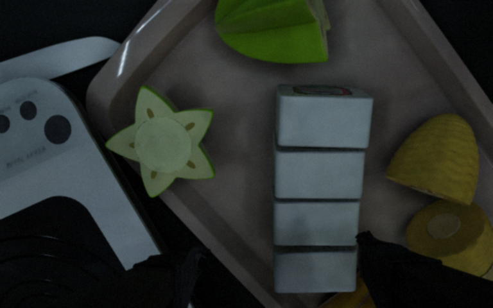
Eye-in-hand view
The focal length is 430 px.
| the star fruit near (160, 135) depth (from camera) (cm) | 18 |
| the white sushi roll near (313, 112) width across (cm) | 4 |
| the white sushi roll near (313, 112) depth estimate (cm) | 17 |
